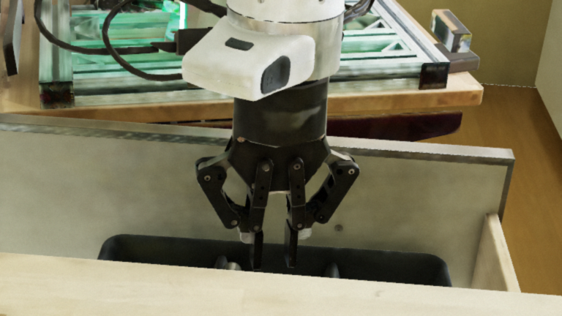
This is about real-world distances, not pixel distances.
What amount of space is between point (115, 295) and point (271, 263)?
313mm

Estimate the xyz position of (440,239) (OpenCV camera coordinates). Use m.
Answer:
(0.157, 0.081, 0.869)

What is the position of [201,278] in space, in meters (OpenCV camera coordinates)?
(-0.053, 0.080, 0.584)

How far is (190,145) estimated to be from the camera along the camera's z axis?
83.2 cm

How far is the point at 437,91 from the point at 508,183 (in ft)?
1.020

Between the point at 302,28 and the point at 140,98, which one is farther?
the point at 140,98

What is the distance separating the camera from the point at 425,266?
0.858 m

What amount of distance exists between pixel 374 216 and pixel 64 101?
15.67 inches

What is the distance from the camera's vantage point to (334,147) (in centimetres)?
82.5

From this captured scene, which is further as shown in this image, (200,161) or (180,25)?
(180,25)

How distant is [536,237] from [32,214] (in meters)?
1.639

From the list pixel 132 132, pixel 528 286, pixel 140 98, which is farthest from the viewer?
pixel 528 286

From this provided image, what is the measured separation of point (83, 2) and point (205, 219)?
58.8 centimetres

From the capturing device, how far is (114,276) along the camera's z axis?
0.581m

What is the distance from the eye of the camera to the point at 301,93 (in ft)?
2.138

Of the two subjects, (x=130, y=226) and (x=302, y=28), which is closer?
(x=302, y=28)

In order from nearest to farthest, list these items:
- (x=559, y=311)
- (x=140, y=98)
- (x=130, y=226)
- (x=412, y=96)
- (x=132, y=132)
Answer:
(x=559, y=311) < (x=132, y=132) < (x=130, y=226) < (x=140, y=98) < (x=412, y=96)

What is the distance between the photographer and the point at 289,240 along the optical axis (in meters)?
0.740

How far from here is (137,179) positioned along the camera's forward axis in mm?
854

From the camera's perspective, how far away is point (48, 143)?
83.9cm

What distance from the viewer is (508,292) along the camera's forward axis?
1.929 feet

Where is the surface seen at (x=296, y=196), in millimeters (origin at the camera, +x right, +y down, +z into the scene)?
(13, 31, 712)

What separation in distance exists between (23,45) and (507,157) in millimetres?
677
